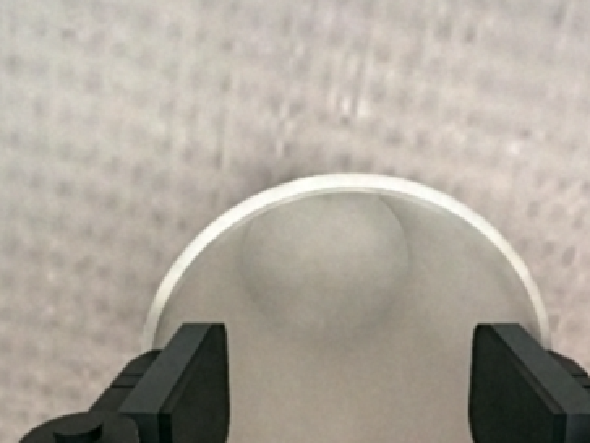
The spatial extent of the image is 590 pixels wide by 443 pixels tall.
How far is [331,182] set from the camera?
101mm

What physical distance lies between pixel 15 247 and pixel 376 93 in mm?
126

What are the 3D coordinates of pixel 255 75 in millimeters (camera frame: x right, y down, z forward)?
(-11, -43, 198)

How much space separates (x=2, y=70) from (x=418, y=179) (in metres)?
0.132

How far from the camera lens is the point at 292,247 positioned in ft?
0.619

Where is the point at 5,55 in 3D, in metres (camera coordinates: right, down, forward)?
(-0.086, -0.049, 0.202)

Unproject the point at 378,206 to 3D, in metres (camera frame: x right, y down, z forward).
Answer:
(0.025, -0.004, 0.186)

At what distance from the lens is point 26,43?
20.1 centimetres

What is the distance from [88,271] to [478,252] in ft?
0.456

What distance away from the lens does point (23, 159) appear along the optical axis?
20.7 cm

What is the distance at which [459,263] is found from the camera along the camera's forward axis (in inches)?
5.46

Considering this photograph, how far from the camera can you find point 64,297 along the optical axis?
21.3cm

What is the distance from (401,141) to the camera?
198 millimetres

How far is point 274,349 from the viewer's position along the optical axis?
0.588 ft

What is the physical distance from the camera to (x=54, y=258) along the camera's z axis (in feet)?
0.692
